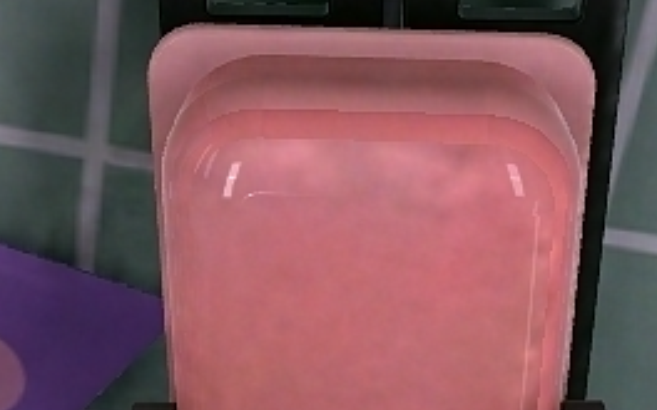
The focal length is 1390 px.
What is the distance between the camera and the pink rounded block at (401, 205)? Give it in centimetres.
Measured from the camera, the pink rounded block at (401, 205) is 14.4 cm away.
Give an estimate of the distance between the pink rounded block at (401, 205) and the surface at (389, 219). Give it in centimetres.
The pink rounded block at (401, 205) and the surface at (389, 219) are 0.2 cm apart.
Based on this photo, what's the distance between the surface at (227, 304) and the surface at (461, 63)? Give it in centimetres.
From the surface at (227, 304) to the surface at (461, 63) it is 3.7 cm.
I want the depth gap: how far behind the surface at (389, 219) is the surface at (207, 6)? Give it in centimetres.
Measured from the camera, the surface at (207, 6) sits behind the surface at (389, 219) by 3.4 cm.
